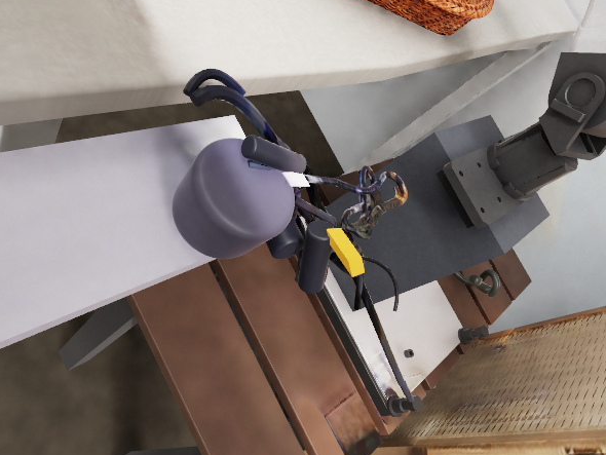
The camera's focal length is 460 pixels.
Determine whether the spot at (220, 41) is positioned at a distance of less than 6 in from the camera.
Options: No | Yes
No
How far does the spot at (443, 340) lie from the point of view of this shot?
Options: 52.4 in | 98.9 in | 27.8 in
27.8 in
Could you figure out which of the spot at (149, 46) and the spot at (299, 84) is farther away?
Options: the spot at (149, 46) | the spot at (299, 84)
the spot at (299, 84)
